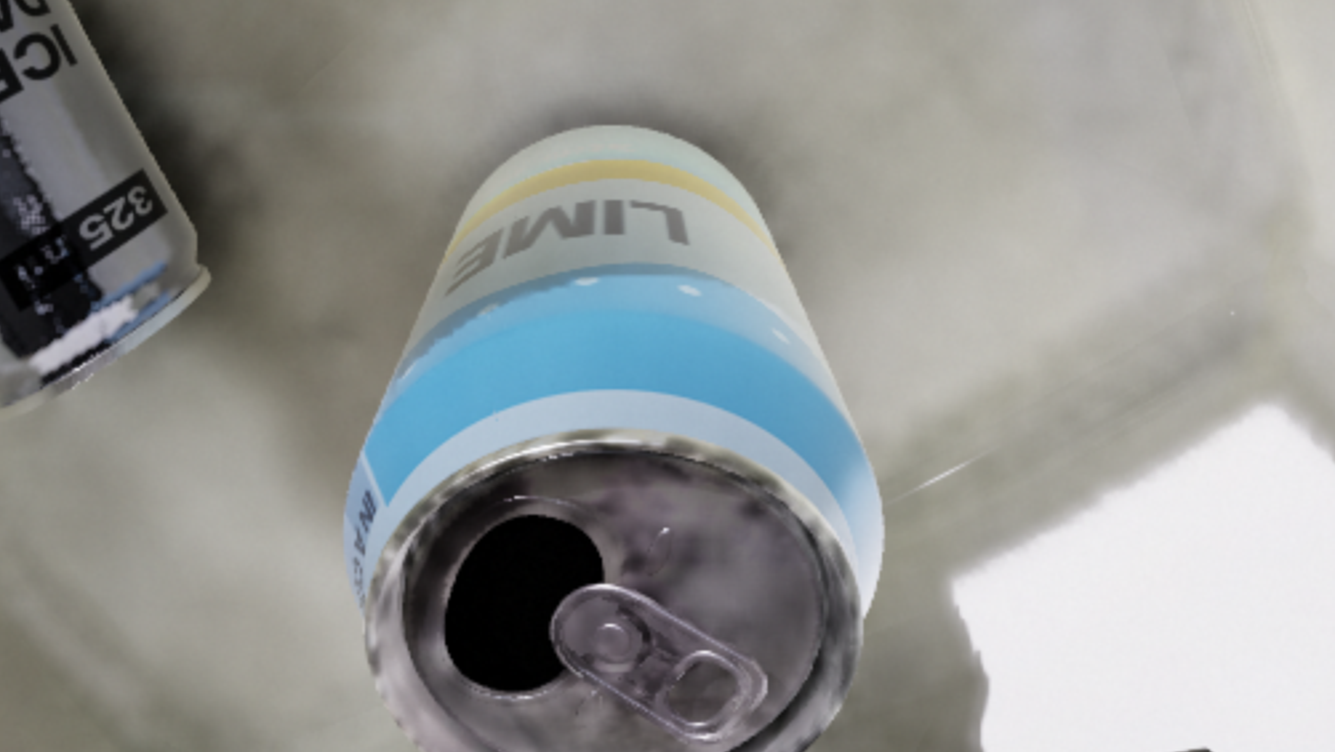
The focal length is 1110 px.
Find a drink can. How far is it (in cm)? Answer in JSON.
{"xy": [675, 601], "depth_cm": 11.5}
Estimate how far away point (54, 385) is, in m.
0.18
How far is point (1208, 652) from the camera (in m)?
0.17
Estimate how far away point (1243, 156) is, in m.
0.22
